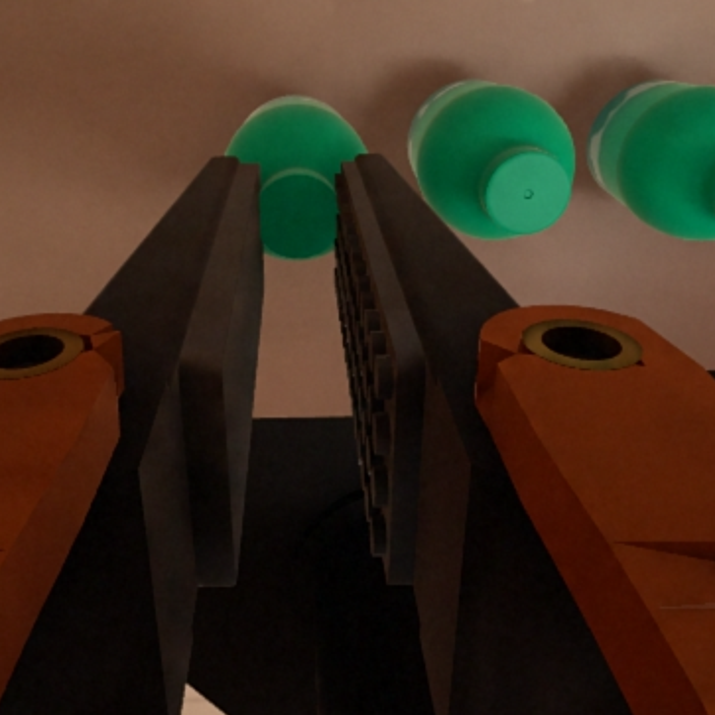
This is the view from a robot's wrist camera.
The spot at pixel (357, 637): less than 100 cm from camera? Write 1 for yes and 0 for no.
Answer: 1
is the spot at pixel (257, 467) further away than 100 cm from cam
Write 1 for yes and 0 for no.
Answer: 0
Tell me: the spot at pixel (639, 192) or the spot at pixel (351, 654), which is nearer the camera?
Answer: The spot at pixel (639, 192).
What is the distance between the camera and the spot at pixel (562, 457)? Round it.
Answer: 3 cm.
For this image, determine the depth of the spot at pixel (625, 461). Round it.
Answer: 3 cm.
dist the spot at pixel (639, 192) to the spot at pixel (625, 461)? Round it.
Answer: 11 cm.
